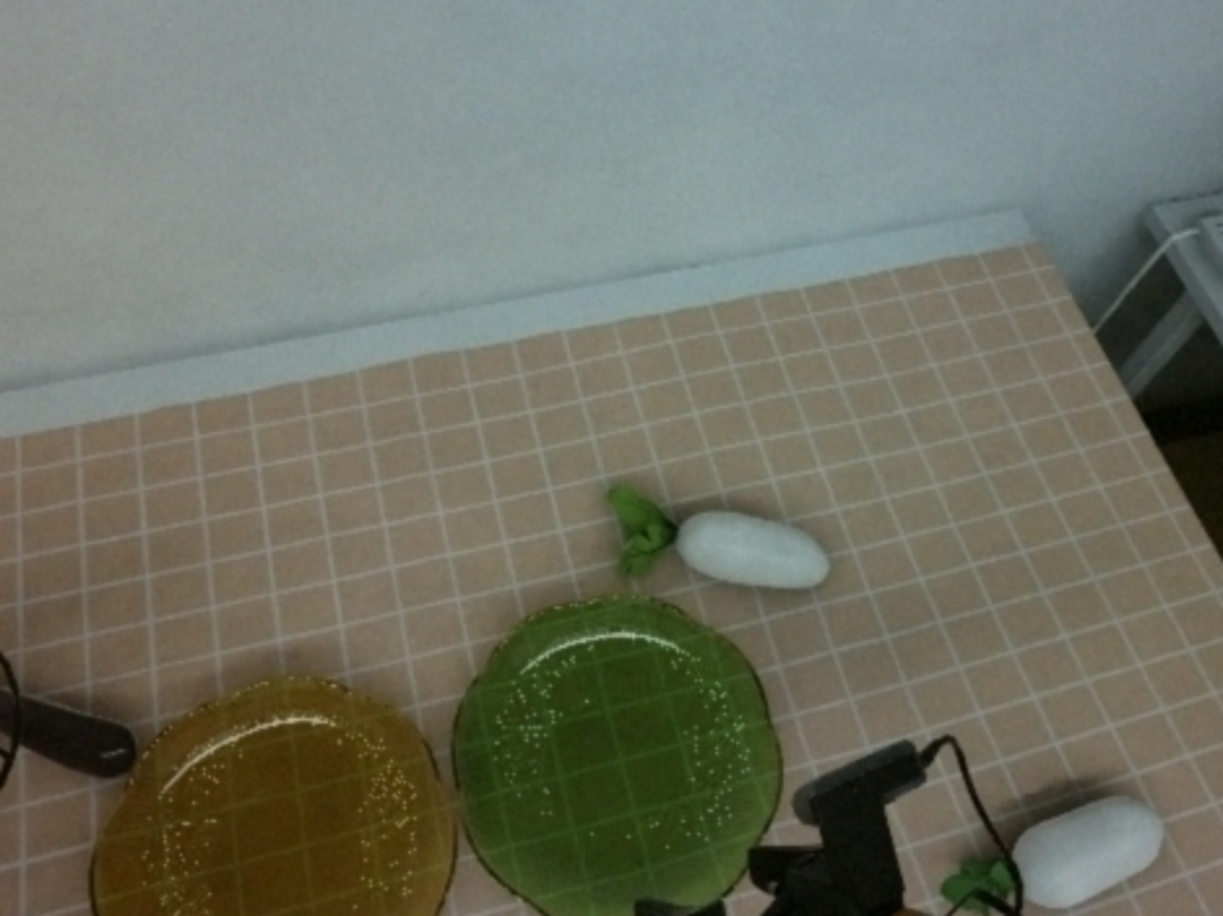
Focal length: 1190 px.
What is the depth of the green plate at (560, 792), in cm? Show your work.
Real size ~ 24.7 cm
Edges: (458, 810), (770, 717)
Size in pixels = sqrt((770 - 458)**2 + (810 - 717)**2) = 326 px
Depth = focal length * real size / size in pixels = 1190 * 24.7 / 326 = 90.2 cm
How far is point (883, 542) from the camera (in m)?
1.052
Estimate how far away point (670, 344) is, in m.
1.144
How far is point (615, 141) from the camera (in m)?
1.005
